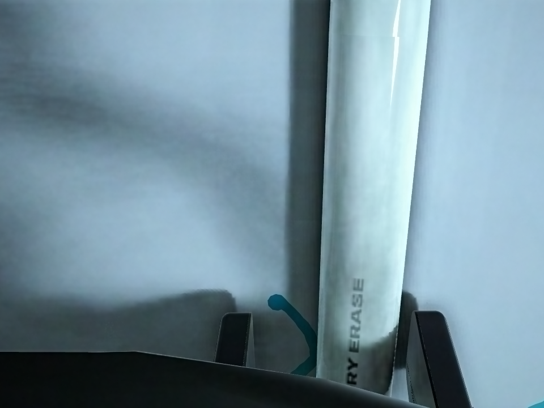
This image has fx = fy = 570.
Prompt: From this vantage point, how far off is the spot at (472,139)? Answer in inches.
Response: Around 4.8 inches.

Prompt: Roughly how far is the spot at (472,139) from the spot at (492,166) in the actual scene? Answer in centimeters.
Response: It's about 0.8 centimeters.

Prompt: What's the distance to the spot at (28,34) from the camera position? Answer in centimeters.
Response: Estimated at 12.1 centimeters.

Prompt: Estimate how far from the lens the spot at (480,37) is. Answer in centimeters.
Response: Close to 11.4 centimeters.

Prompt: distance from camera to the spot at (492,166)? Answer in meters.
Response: The depth is 0.123 meters.

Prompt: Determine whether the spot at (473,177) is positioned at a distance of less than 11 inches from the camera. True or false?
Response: true

